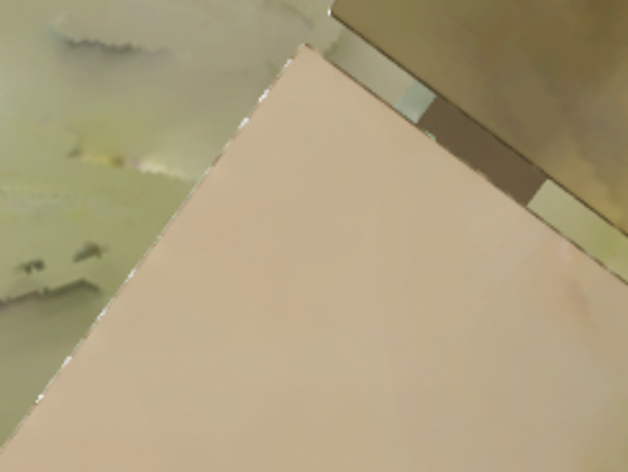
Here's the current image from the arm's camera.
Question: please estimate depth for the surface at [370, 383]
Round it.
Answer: 9 inches

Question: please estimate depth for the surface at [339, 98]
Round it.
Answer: 9 inches

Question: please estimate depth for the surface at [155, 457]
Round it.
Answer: 9 inches

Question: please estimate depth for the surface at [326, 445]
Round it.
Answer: 9 inches

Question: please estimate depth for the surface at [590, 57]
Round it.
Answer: 9 inches

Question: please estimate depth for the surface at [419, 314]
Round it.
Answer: 9 inches

